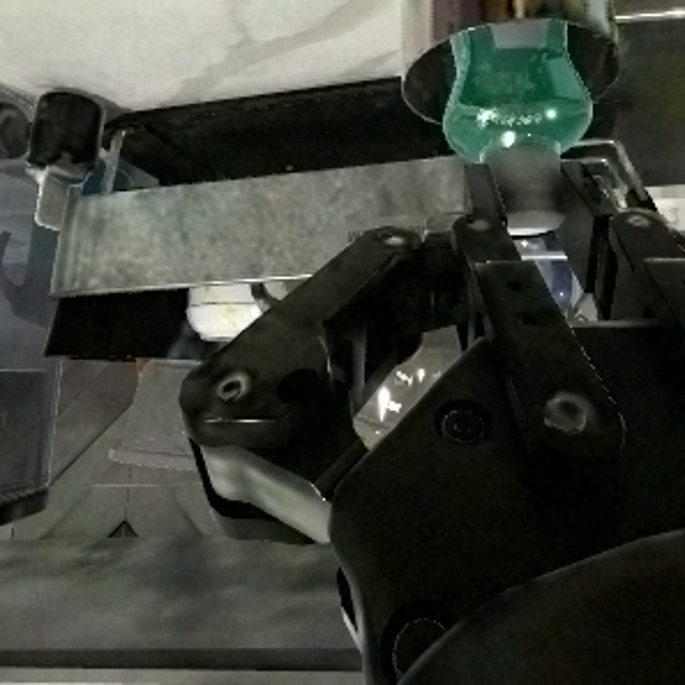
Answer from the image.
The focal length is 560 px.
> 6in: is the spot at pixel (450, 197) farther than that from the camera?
Yes
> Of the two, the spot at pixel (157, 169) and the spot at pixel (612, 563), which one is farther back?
spot at pixel (157, 169)
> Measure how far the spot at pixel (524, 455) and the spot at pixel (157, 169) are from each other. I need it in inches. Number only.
18
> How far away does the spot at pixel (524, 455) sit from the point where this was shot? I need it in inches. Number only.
3
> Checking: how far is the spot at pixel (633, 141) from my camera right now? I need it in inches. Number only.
23
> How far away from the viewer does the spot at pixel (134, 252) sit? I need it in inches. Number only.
14
